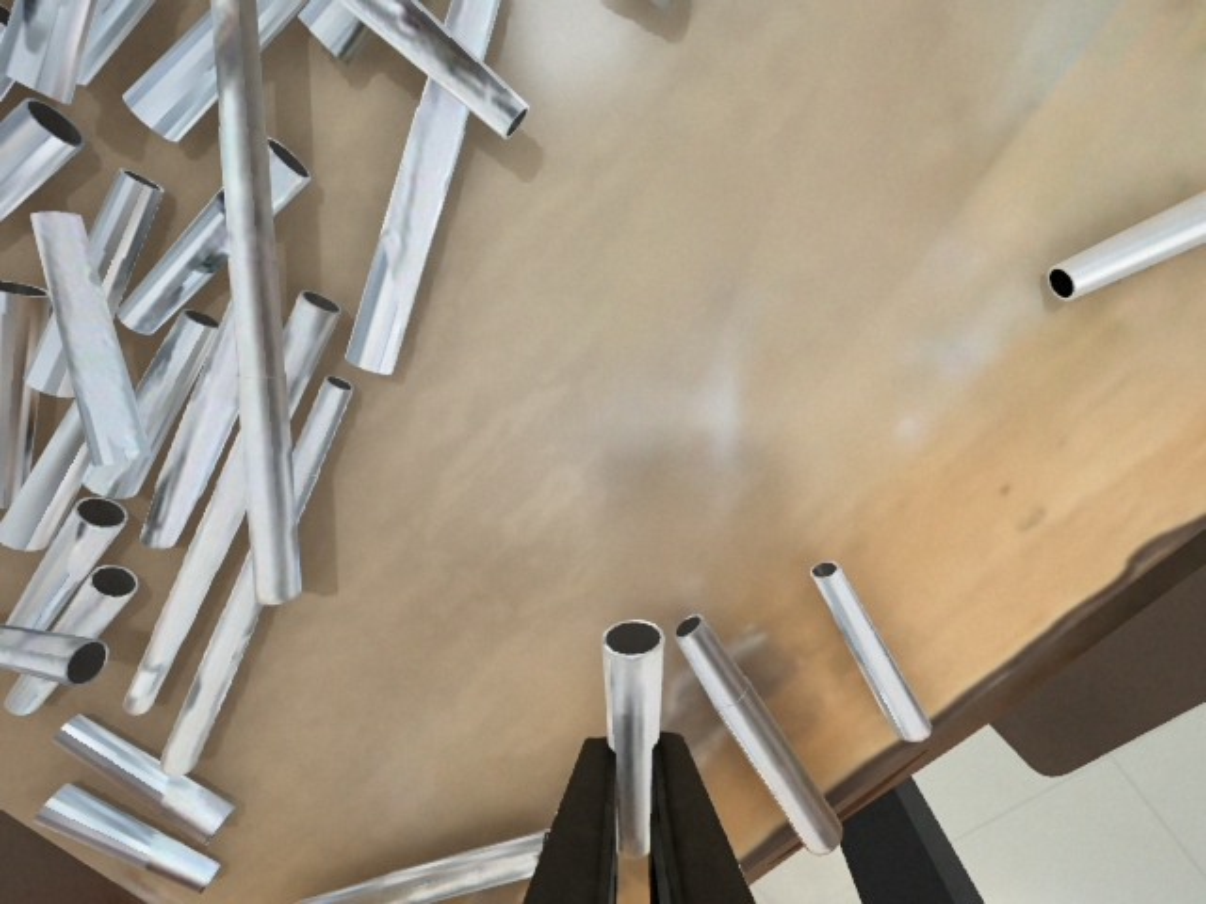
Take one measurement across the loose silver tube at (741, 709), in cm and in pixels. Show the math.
True size ≈ 5.9 cm
Edge pixels: (683, 619), (833, 850)
Size in the image = √((833 - 683)² + (850 - 619)²) = 275 px
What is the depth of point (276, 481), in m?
0.097
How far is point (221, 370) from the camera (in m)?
0.099
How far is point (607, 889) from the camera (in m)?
0.060
